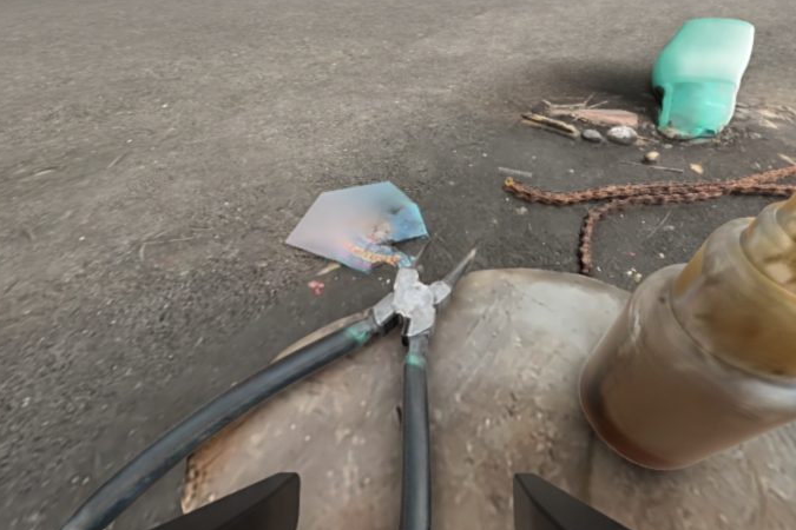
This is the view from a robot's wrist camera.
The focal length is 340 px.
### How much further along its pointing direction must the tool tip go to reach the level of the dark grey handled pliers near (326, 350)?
5.3 centimeters

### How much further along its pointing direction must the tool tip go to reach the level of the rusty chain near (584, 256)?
18.4 centimeters

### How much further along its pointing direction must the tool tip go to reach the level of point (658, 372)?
0.7 centimeters

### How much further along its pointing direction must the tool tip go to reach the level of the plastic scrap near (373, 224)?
17.6 centimeters

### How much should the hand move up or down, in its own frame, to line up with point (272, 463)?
down: 1.2 centimeters

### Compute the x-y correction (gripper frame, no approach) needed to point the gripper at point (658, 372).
right: 5.7 centimeters, up: 2.4 centimeters

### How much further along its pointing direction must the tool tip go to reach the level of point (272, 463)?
4.2 centimeters

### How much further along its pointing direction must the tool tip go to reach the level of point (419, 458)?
3.2 centimeters

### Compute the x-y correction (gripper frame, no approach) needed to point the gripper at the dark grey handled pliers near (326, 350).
left: 3.4 centimeters, up: 2.1 centimeters

